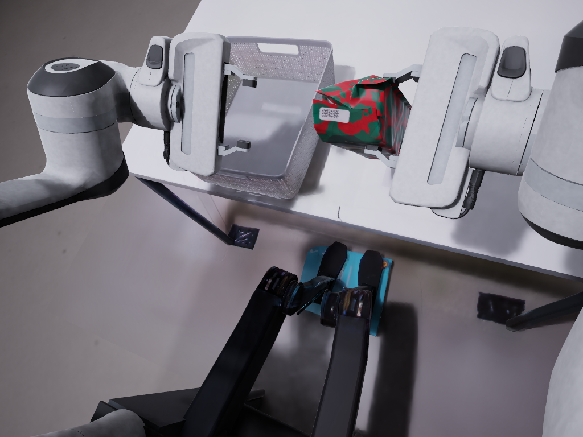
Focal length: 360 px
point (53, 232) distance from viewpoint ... 190.2 centimetres
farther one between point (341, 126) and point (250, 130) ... Point (250, 130)
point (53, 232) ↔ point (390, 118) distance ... 203.6 centimetres
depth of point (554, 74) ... 75.0 centimetres
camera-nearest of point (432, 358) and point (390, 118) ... Point (390, 118)
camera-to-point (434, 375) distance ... 125.3 centimetres
